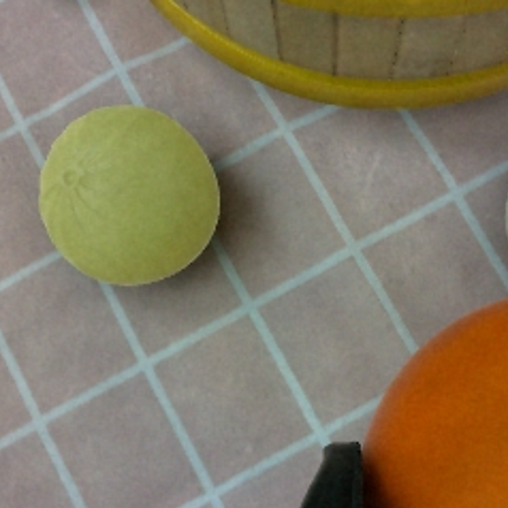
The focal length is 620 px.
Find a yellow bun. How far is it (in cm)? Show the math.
Location: (131, 212)
Edge pixels: (86, 113), (168, 277)
Span in pixels = √((168 − 86)² + (277 − 113)²) = 183 px
Actual span ≈ 5.3 cm
Distance = focal length × actual span ÷ span in pixels = 620 × 5.3 ÷ 183 = 18.0 cm
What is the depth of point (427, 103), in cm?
21.1
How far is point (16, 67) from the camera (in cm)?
22.0
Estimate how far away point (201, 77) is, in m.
0.22
